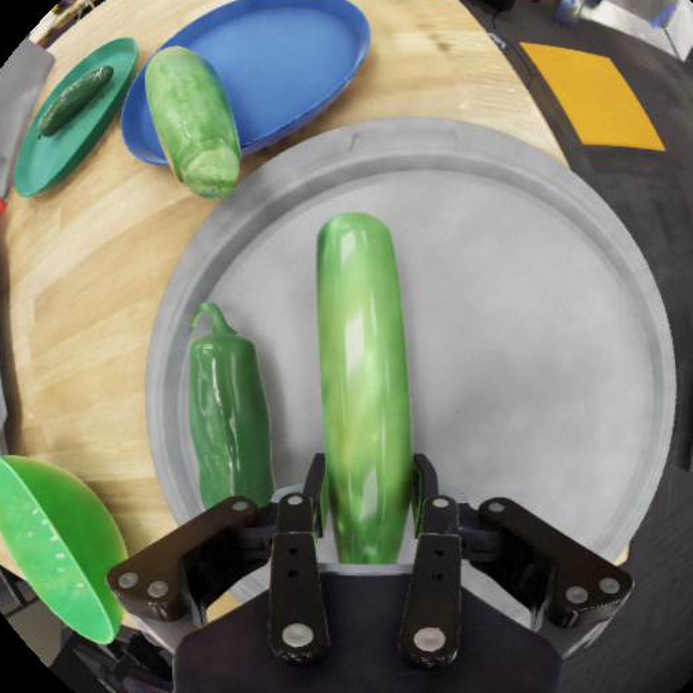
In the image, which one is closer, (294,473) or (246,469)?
(246,469)

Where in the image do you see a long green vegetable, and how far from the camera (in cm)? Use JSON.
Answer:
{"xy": [205, 120], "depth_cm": 10.4}

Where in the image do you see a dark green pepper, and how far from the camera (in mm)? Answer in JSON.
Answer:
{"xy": [237, 398], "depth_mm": 128}

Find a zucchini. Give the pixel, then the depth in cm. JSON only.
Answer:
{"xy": [382, 410], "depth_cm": 11.6}

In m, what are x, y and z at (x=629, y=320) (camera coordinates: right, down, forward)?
(0.167, -0.015, 0.136)

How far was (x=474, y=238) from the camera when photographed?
146mm

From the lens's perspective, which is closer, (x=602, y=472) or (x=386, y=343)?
(x=386, y=343)

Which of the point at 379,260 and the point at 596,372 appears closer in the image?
the point at 379,260

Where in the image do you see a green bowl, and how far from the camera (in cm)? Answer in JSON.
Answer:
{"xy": [64, 500], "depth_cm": 13.0}

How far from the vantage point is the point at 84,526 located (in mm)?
130

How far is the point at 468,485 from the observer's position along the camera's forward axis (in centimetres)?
15.0

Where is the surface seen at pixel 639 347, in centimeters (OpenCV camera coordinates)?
(17.6, 0.2, 13.6)

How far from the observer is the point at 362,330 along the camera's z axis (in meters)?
0.115

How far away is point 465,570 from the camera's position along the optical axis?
0.494 feet

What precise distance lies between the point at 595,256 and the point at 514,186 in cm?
6.3

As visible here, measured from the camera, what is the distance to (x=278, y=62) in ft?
0.505

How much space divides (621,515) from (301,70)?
1.207 ft

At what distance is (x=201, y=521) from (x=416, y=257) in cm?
14.3

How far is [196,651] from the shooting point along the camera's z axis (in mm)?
40

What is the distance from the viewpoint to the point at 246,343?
13.4 cm

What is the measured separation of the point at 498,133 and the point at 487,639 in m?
0.209
